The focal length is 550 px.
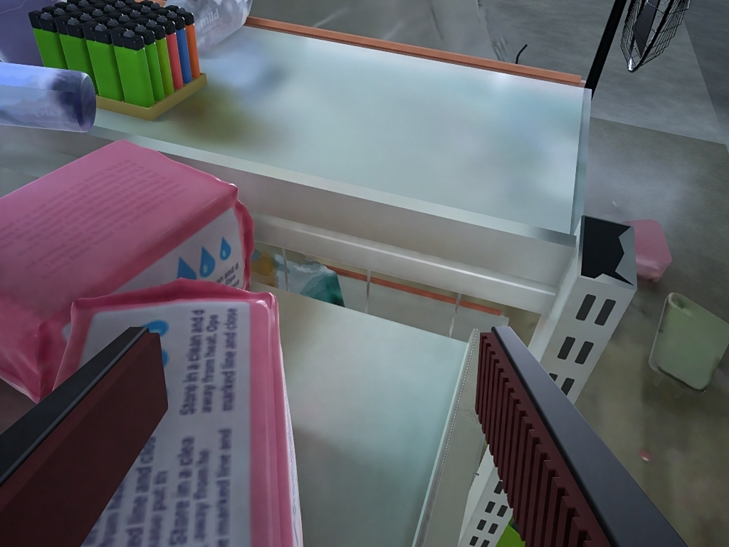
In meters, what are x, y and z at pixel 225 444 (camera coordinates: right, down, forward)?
(-0.042, 0.051, 0.166)

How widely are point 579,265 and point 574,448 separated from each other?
0.725 ft

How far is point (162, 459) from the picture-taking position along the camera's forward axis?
16.1cm

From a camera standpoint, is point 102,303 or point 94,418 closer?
point 94,418

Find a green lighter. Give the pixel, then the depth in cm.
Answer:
(132, 43), 37.9 cm

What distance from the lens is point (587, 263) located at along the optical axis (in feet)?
0.954

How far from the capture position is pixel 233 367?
18.8 centimetres

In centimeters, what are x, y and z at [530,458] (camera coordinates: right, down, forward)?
(2.8, 3.1, 9.2)

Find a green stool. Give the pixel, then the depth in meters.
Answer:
(674, 357), 1.750 meters

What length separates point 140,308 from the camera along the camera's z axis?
20.8cm

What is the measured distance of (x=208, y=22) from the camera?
51.7cm

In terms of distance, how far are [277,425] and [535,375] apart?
95mm

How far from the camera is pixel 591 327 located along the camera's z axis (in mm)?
301

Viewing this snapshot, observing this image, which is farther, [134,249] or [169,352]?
[134,249]

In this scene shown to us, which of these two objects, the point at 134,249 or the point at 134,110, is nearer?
the point at 134,249

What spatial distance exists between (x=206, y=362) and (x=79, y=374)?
3.14 inches

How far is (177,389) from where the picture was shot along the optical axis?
0.180 metres

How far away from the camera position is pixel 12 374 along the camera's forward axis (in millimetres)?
249

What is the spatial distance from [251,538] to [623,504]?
4.12 inches
